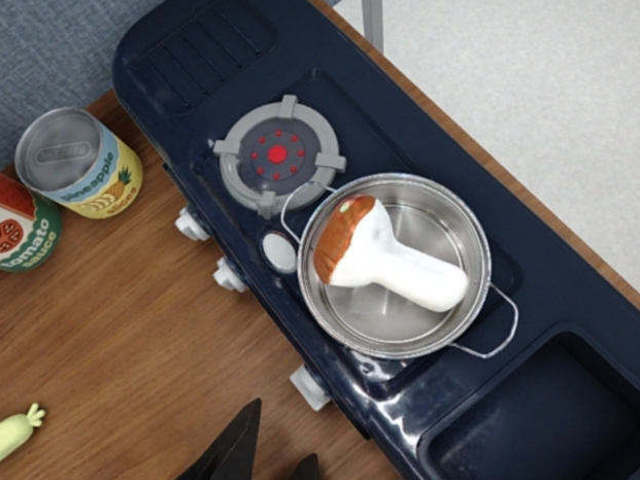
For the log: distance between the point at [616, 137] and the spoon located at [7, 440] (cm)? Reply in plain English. About 117.5 cm.
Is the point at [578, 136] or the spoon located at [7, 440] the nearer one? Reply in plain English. I'd say the spoon located at [7, 440].
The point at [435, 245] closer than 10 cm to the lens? Nope.
